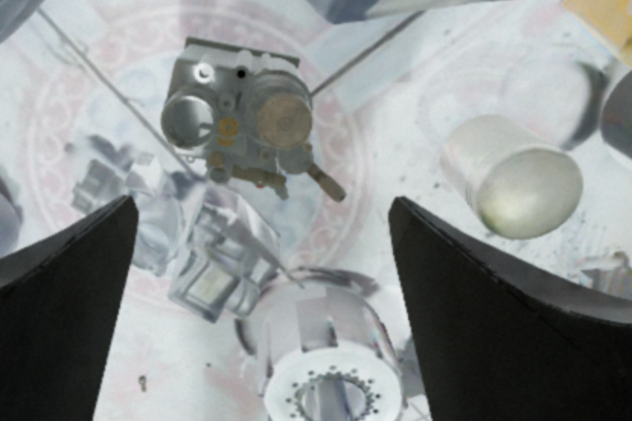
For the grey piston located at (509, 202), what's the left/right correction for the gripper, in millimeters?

right: 137 millimeters

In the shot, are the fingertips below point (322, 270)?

nope

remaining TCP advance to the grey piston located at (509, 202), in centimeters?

6.5 centimeters

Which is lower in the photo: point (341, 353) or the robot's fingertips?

point (341, 353)

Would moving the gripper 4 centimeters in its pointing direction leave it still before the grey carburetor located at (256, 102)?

yep

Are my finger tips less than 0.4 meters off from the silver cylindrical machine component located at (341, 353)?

yep

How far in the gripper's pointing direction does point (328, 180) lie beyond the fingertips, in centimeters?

5.1 centimeters

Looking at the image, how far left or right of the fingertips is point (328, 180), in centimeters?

right: 3.1 centimeters

